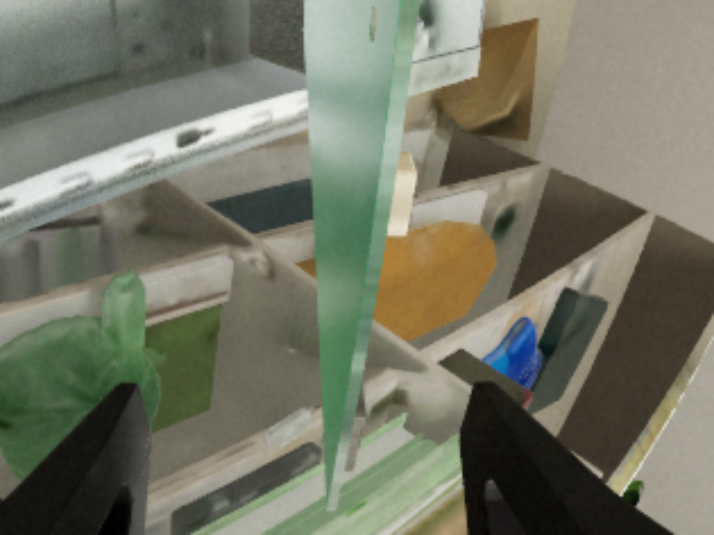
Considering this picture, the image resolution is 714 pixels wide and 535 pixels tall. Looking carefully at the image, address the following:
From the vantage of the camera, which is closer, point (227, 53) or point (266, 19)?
point (266, 19)

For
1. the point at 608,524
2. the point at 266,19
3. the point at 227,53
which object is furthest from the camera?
the point at 227,53

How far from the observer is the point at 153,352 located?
2.231 ft

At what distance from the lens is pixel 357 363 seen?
7.8 centimetres

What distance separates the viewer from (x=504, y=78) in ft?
4.172

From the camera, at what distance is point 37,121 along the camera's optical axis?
307mm

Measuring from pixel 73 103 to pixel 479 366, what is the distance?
1.524 ft

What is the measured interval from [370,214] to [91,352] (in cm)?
55.3

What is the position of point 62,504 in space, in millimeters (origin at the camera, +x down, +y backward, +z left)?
(25, -56, 30)

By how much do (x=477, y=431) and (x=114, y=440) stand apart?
51 mm

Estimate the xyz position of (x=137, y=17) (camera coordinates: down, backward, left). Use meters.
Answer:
(-0.148, -0.329, 0.128)

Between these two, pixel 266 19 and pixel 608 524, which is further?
pixel 266 19

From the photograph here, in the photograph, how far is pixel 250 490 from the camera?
1.432 feet

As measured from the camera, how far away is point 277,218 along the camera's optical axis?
1131 millimetres

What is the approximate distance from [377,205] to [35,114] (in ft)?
1.039

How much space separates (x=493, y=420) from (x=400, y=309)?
3.130ft

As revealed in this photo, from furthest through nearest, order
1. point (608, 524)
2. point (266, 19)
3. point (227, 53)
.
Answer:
point (227, 53) → point (266, 19) → point (608, 524)

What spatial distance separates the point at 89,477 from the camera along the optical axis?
6.3cm

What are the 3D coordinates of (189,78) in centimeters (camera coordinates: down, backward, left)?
(-12.0, -37.1, 10.5)

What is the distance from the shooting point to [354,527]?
0.411 meters

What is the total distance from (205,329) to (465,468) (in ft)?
2.188

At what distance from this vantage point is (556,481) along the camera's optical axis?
0.065 m
